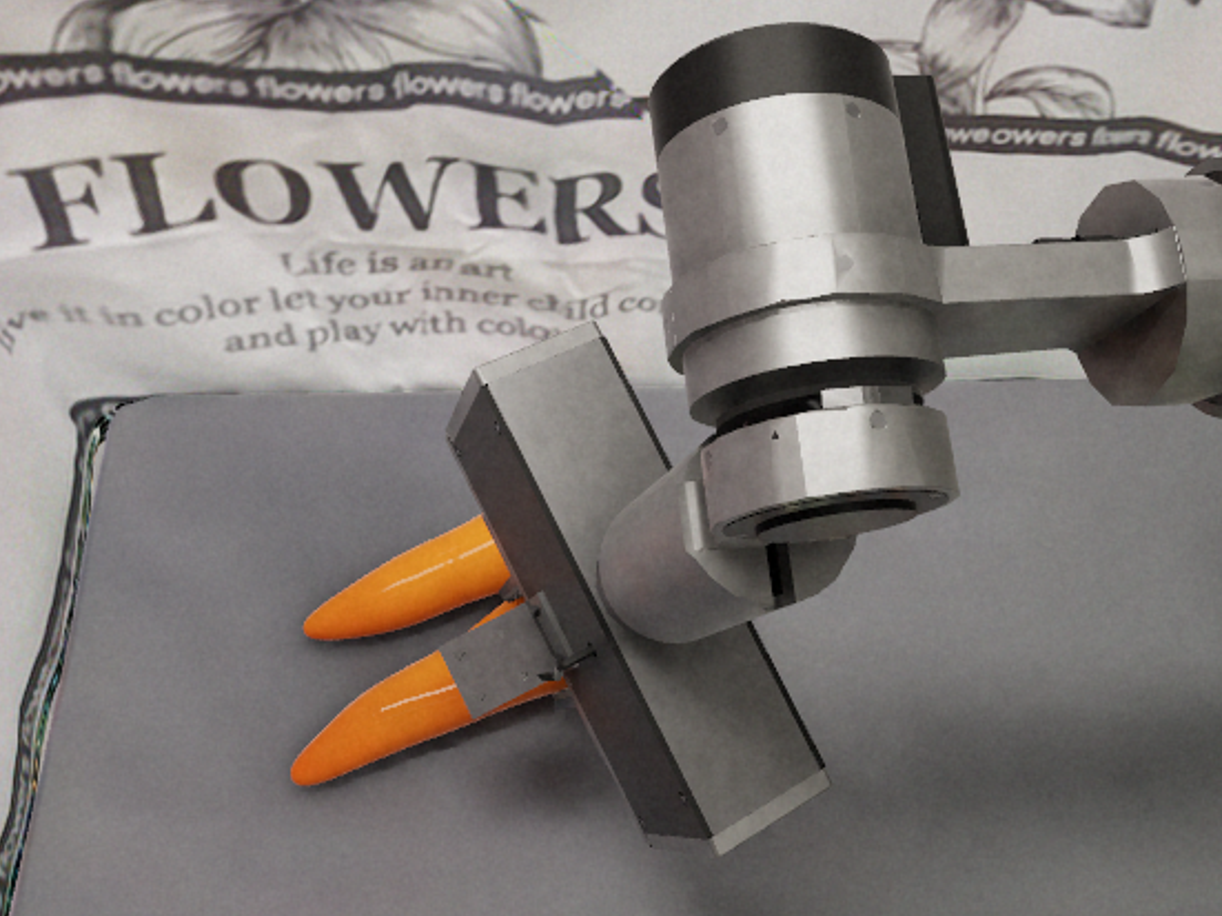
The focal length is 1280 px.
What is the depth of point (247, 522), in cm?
59.2
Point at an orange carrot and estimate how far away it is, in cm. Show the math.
Location: (398, 602)
Edges: (386, 561), (416, 622)
Size in the image = sqrt((416 - 386)^2 + (622 - 561)^2) = 68 px
Physical size ≈ 3.0 cm
Depth = focal length * physical size / size in the image = 1280 * 3.0 / 68 = 56.5 cm
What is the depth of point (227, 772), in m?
0.52
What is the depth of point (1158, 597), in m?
0.65
